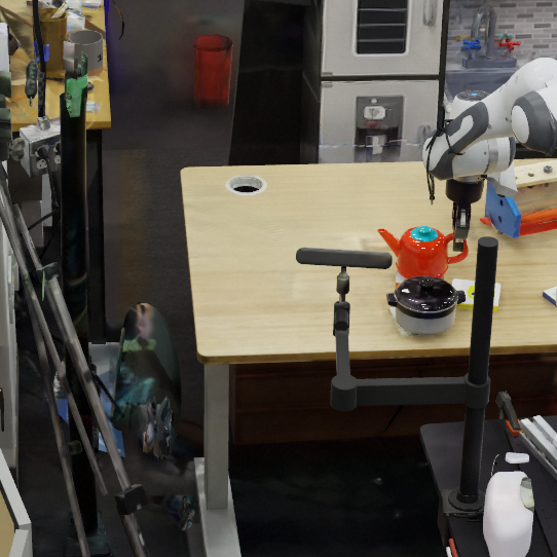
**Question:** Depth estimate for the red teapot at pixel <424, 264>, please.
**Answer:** 4.38 metres

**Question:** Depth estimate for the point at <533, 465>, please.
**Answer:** 4.00 metres

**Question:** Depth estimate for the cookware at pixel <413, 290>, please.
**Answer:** 4.26 metres

